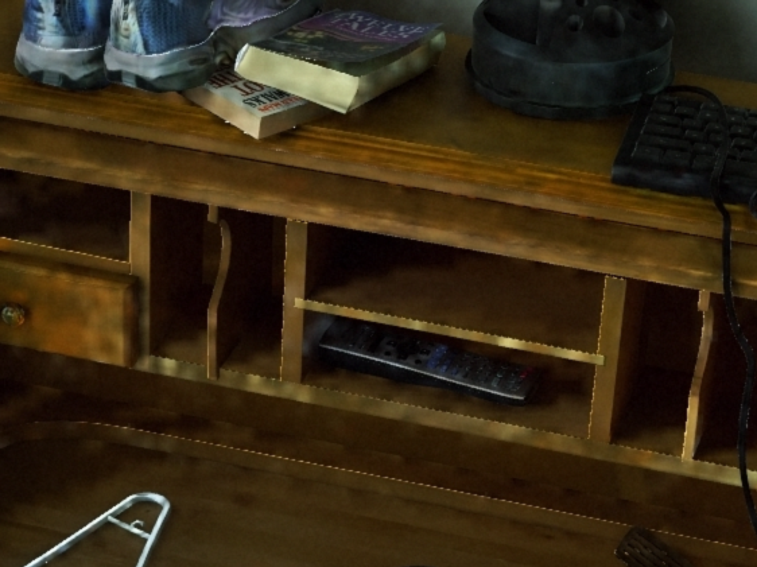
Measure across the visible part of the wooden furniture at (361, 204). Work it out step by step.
Actual size ≈ 4.2 cm
Edges: (357, 230), (365, 180)
Size in pixels = √((365 − 357)² + (230 − 180)²) = 51 px
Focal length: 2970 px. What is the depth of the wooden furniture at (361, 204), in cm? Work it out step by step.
Distance from the camera = focal length × actual size ÷ size in pixels = 2970 × 4.2 ÷ 51 = 244.6 cm
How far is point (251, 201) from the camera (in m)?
2.40
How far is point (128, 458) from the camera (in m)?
2.72
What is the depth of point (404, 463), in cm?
270.1
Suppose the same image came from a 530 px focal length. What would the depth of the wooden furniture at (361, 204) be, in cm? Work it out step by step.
Distance from the camera = focal length × actual size ÷ size in pixels = 530 × 4.2 ÷ 51 = 43.6 cm
